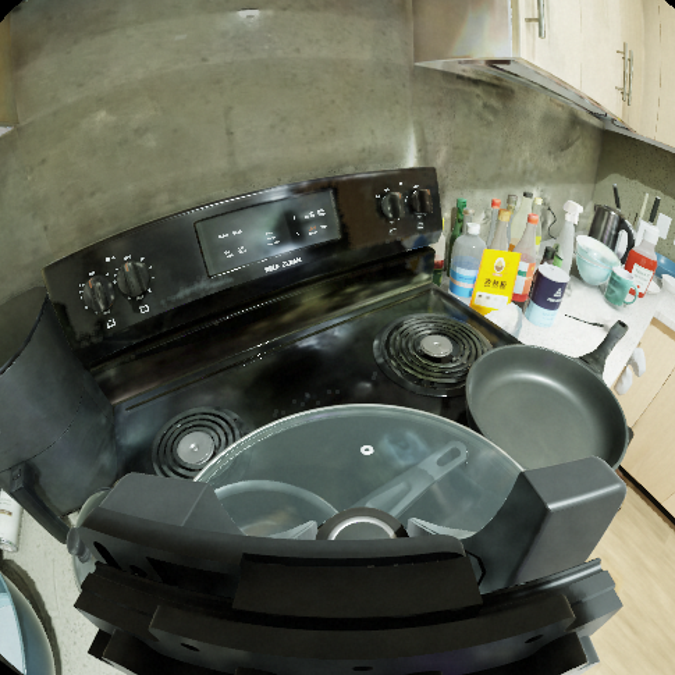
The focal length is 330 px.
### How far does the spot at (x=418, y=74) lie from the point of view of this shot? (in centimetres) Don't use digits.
fifty-five centimetres

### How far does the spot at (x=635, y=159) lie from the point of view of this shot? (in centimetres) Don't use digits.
ninety-four centimetres

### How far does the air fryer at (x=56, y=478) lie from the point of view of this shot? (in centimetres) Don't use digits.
thirty-three centimetres

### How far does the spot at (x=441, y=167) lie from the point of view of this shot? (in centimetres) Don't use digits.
seventy-three centimetres

